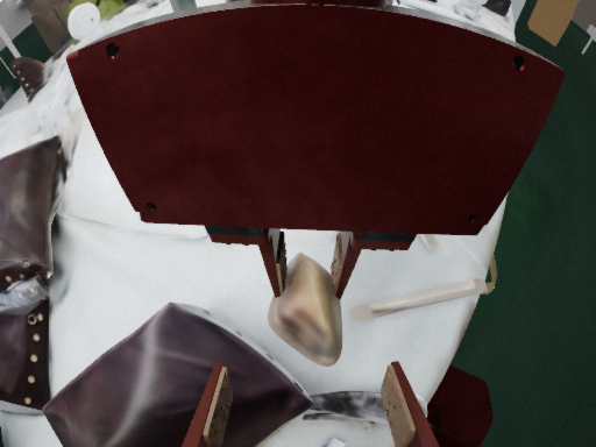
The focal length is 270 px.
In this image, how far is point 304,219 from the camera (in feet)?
0.310

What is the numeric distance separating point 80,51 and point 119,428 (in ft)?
1.008

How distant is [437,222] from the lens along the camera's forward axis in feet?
0.301

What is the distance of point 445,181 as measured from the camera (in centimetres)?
7.7

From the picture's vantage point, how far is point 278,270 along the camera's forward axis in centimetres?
14.2

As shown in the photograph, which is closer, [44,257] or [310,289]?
[310,289]

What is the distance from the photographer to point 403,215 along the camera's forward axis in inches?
3.55

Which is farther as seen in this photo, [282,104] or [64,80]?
[64,80]

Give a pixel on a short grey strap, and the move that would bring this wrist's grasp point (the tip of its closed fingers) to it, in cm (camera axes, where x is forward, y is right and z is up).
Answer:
(350, 404), offset (15.1, 5.7, -13.4)

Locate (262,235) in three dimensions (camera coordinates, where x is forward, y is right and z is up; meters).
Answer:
(0.108, -0.014, -0.005)

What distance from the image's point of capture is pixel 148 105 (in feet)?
0.204

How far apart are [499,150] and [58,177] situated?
2.194 feet

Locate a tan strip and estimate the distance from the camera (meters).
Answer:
(396, 303), 0.341 meters

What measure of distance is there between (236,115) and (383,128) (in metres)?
0.038

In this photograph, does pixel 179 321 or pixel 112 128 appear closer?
pixel 112 128

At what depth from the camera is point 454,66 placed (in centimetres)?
5.0

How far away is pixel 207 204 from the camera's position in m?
0.091

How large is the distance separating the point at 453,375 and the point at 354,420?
2.375ft

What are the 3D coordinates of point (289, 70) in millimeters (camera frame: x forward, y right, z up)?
(56, -2, 35)
